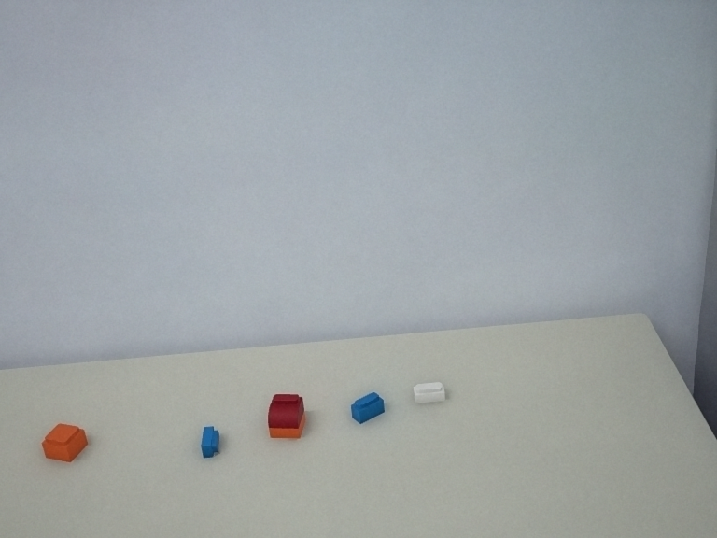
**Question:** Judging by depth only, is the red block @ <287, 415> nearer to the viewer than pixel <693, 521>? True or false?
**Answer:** False.

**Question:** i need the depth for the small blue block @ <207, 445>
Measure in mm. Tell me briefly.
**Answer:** Close to 961 millimeters.

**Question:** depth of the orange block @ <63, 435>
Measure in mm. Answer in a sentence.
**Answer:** It's 982 millimeters away.

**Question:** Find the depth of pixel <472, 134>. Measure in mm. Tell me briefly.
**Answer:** About 1032 millimeters.

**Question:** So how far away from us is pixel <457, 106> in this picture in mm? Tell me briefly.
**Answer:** Depth: 1018 millimeters.

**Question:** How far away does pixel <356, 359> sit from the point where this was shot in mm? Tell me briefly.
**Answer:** Close to 1101 millimeters.

